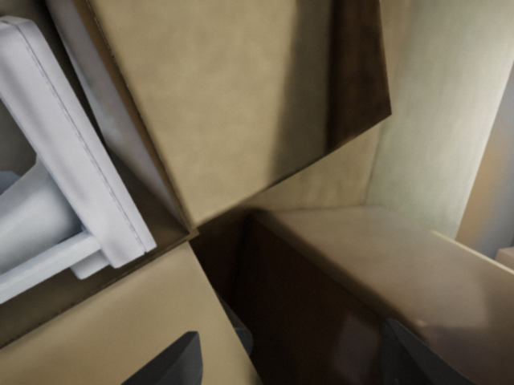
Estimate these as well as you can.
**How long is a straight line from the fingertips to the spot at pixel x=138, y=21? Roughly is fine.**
~18 cm

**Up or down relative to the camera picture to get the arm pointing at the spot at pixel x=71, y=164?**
Up

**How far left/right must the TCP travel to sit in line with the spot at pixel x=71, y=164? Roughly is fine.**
Left by 12 cm

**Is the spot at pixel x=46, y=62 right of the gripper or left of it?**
Left

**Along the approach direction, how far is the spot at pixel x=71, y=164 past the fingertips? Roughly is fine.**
~12 cm

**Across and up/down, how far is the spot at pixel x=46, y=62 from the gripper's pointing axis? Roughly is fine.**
Left by 12 cm; up by 6 cm

